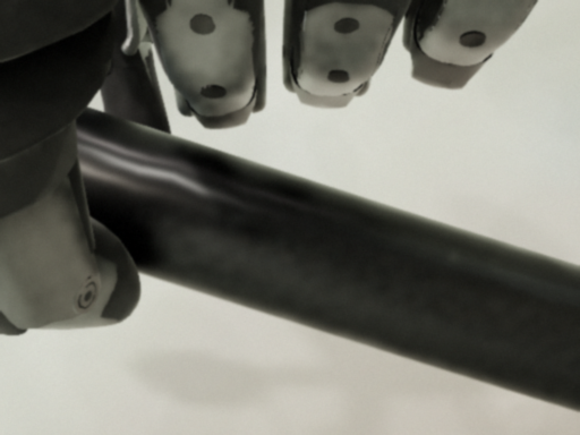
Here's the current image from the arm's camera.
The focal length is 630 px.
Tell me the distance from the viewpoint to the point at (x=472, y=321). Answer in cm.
8.7 centimeters from the camera.
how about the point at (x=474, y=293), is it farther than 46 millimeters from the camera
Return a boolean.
true
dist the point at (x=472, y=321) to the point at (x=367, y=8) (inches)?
1.9 inches
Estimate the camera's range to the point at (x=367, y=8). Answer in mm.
Close to 59 millimeters.
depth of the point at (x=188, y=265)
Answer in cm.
It's 8.8 centimeters away.
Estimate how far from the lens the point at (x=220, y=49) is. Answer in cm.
The depth is 6.3 centimeters.
